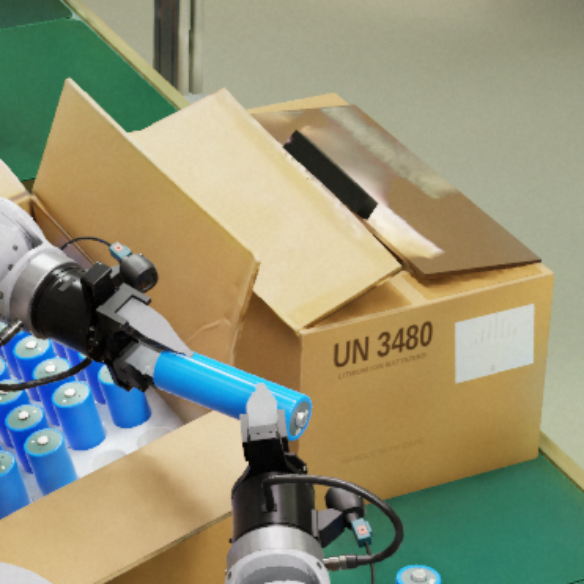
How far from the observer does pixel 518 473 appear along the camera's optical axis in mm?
2499

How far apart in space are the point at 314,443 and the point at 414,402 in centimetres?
11.8

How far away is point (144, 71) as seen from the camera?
3344 mm

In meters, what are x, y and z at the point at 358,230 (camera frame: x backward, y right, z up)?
(-2.375, 0.067, 0.062)

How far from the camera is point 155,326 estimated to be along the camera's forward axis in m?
1.984

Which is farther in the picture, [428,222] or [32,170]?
[32,170]

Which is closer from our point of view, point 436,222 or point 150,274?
point 150,274

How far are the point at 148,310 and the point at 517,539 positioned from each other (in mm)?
582

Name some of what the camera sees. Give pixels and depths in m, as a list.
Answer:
- blue cylindrical battery [81,421]: 2.282 m

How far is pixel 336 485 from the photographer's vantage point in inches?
70.53

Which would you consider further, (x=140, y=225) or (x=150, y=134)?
(x=150, y=134)

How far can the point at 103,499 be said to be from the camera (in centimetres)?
205.9

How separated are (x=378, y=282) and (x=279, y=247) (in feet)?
0.447

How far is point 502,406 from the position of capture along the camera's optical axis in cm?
246.7

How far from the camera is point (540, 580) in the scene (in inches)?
91.81

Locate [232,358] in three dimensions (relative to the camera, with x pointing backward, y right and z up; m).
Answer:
(-2.129, -0.054, -0.060)

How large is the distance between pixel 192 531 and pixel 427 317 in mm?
459

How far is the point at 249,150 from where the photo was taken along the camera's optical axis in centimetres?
254.4
